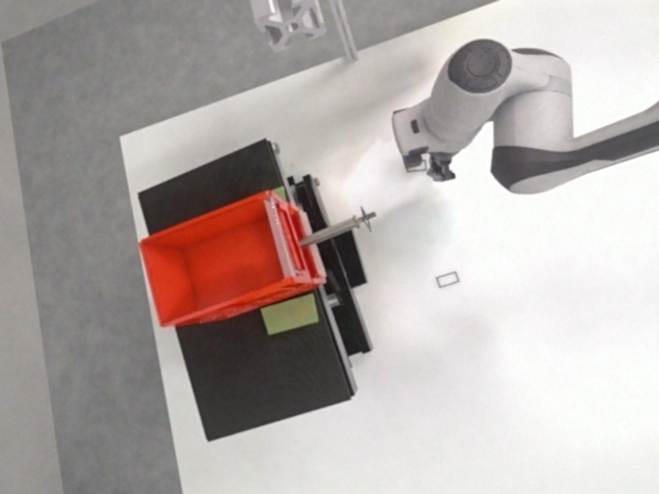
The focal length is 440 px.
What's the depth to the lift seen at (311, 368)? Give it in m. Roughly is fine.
Approximately 0.60 m

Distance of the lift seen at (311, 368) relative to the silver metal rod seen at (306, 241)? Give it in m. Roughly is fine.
Approximately 0.18 m

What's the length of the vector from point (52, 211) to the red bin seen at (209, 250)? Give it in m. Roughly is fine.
Approximately 1.77 m

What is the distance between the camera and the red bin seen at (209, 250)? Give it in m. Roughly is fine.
Approximately 0.56 m

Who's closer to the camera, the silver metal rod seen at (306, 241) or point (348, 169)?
The silver metal rod seen at (306, 241)

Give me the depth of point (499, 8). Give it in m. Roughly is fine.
Approximately 0.87 m

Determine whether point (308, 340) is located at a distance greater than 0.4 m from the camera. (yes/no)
Yes

